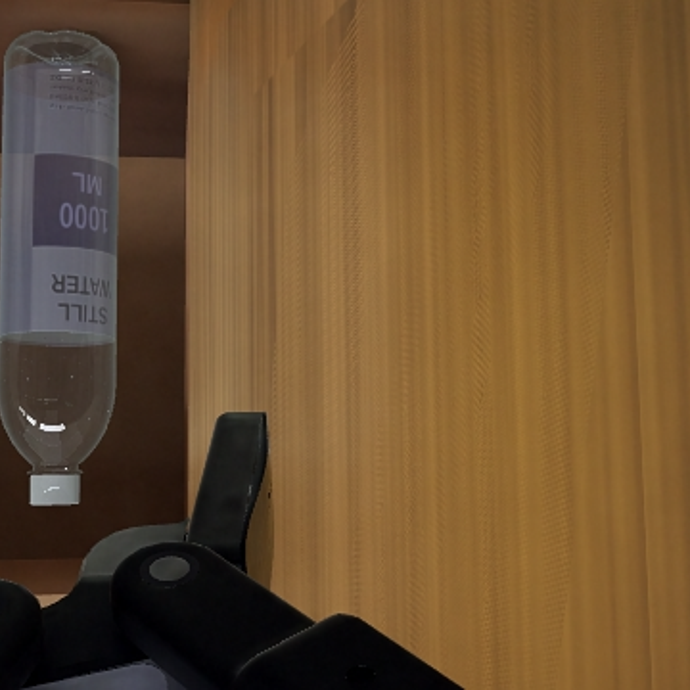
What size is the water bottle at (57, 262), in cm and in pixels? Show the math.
Physical size ≈ 27.1 cm
Opposite edges: (55, 475), (60, 30)
Size in the image = √((60 - 55)² + (475 - 30)²) = 445 px
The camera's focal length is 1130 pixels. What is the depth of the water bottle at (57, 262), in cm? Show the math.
Distance from the camera = focal length × physical size / size in the image = 1130 × 27.1 / 445 = 68.8 cm
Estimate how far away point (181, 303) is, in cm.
96.9
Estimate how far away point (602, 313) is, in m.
0.27
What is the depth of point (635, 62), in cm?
26.3
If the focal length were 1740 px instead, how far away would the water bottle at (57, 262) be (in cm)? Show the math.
Distance from the camera = focal length × physical size / size in the image = 1740 × 27.1 / 445 = 106.0 cm
